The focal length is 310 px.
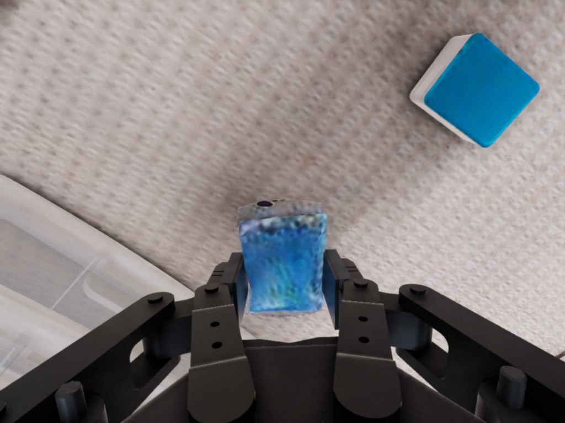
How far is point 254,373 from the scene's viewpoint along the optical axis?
73 mm

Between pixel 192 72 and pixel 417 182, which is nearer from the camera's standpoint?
pixel 192 72

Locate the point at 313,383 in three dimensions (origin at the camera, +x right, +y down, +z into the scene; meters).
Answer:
(0.007, 0.039, 0.069)

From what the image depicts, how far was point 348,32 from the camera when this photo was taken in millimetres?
146

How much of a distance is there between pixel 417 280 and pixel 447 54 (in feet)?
0.455

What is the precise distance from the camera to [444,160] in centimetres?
17.5

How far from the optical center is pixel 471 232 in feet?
0.644

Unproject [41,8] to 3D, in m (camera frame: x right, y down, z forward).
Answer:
(-0.106, -0.089, 0.136)

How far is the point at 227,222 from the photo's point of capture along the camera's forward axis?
0.187m

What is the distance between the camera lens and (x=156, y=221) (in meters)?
0.185

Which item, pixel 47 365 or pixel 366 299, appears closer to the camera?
pixel 47 365

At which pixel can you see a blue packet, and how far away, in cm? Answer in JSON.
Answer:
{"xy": [283, 278], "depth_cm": 14.6}

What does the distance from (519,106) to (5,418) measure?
201 mm

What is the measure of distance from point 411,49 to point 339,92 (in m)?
0.039

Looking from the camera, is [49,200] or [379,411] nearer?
[379,411]

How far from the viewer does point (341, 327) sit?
3.13 inches

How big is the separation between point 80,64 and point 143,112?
0.109ft

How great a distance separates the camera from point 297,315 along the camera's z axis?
0.169 meters
